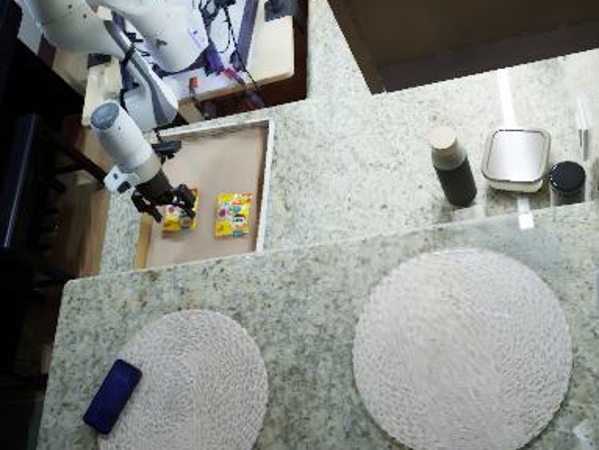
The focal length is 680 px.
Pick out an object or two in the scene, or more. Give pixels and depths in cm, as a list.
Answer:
- piano bench [3, 169]: 256.7 cm
- food box [510, 171]: 137.7 cm

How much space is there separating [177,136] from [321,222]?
50.3cm

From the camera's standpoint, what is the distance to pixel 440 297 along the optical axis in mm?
1259

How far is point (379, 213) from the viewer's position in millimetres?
1520

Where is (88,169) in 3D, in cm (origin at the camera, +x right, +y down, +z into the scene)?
(-90.4, -23.8, 293.7)

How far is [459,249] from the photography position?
128.7cm

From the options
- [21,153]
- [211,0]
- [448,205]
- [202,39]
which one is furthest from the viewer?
[21,153]

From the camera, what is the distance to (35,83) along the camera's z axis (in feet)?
10.314

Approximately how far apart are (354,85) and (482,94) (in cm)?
32.6

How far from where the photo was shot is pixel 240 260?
1.460 metres

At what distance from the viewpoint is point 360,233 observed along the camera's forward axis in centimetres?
151.5

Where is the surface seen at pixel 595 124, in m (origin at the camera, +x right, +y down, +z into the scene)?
(0.458, -0.156, 1.029)

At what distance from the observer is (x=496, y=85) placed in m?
1.550

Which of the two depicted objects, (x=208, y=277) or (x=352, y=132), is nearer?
(x=208, y=277)

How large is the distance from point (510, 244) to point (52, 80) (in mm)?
2505

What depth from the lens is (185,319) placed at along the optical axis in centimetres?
144.0

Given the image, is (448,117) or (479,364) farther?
(448,117)

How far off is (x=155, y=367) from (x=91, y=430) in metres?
0.181
